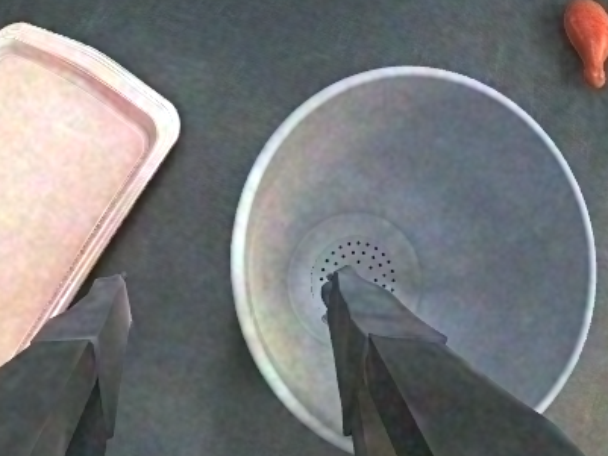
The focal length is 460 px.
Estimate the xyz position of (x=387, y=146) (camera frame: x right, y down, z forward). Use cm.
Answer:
(3.6, -3.5, 19.4)

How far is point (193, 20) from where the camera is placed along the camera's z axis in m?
0.254

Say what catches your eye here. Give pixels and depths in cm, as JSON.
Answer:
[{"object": "pink tray", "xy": [25, 143], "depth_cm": 22.5}]

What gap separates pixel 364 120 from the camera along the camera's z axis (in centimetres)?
16.7

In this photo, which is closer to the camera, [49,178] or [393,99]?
[393,99]

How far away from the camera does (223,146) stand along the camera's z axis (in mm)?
242

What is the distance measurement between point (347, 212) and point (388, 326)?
0.162m

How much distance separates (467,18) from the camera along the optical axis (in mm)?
283

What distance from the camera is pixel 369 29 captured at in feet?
0.883

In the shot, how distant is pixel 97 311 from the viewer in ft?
0.256

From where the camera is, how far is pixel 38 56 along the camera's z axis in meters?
0.229

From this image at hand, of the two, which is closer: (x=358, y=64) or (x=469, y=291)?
(x=469, y=291)

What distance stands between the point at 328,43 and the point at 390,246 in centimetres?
12.7

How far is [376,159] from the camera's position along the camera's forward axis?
0.205 metres

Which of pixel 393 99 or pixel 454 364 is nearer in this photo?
pixel 454 364

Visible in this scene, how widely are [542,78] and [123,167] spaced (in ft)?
0.925

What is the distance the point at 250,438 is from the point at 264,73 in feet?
0.660

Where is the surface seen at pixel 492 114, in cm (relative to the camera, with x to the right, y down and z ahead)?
(6.8, -4.0, 15.1)
